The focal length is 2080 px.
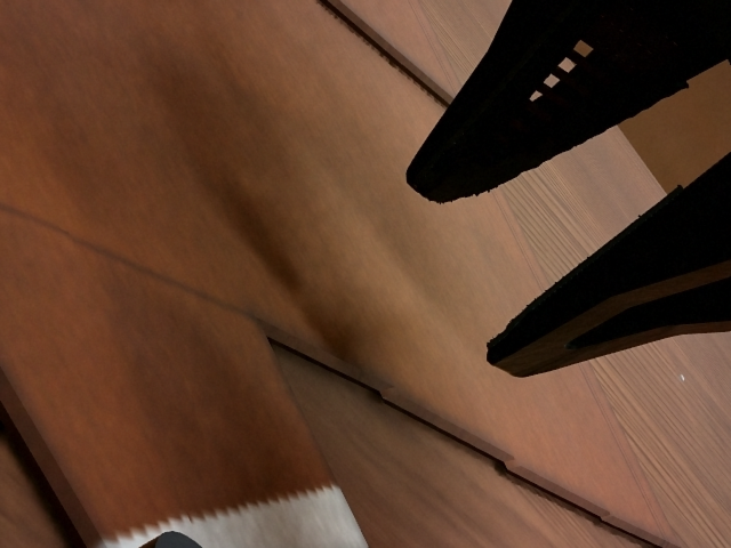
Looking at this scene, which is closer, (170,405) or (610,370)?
(170,405)

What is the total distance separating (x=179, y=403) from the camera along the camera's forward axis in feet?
1.117

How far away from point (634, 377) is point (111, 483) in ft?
1.589

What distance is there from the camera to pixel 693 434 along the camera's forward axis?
2.679 feet

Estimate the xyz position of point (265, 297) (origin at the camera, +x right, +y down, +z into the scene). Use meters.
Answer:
(-0.020, 0.005, 0.411)

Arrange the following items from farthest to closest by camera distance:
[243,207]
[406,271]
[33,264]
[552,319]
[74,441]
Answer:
[406,271] > [243,207] > [552,319] > [33,264] > [74,441]

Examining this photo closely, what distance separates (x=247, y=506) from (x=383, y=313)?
14.4 centimetres

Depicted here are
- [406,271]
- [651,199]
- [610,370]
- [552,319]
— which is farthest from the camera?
[651,199]

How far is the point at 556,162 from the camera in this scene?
874 mm

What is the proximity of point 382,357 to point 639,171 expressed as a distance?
672mm

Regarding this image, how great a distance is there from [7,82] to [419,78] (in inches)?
12.69

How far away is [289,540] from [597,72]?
0.127 metres

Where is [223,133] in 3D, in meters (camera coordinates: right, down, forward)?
(-0.030, -0.030, 0.444)

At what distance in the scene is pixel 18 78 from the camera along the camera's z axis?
354 millimetres

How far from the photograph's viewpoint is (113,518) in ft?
0.969

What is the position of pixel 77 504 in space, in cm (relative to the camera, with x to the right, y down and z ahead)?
(-4.0, 3.2, 28.9)

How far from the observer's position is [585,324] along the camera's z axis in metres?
0.400

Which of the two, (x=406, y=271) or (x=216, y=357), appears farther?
(x=406, y=271)

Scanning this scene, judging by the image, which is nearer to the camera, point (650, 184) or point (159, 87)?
point (159, 87)

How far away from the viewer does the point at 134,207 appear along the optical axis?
371mm

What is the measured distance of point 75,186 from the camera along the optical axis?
35.1 centimetres

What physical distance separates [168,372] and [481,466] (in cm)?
17.8

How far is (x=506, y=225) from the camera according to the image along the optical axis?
673 millimetres
